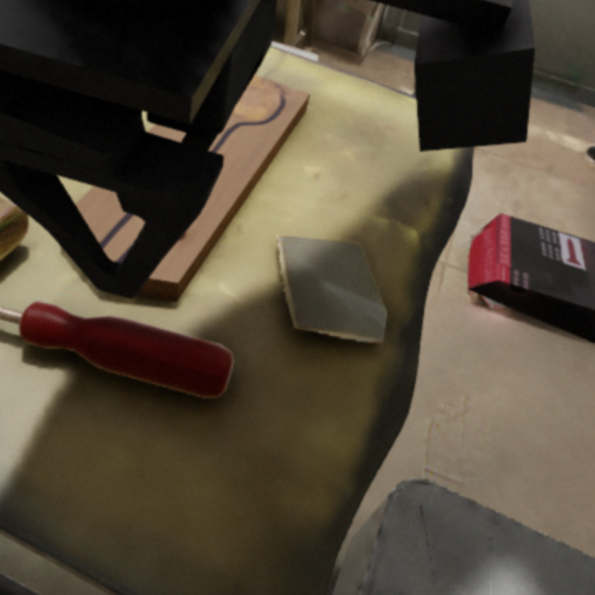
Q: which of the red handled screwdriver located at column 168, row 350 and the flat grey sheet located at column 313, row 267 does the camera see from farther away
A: The flat grey sheet
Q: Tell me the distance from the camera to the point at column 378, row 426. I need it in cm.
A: 26.5 cm
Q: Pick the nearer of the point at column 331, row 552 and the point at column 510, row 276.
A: The point at column 331, row 552
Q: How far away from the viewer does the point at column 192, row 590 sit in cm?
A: 20.3 cm
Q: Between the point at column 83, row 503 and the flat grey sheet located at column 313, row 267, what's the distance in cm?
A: 16.4 cm
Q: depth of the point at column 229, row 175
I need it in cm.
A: 33.8 cm
